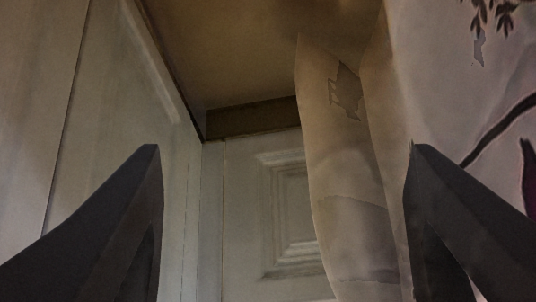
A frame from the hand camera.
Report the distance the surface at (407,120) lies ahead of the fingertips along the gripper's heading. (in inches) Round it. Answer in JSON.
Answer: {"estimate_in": 12}
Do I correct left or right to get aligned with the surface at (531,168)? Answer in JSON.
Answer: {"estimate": "right"}
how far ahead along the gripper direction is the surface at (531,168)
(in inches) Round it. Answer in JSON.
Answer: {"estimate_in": 5}
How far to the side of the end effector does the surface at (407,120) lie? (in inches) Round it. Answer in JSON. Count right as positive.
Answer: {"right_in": 5}
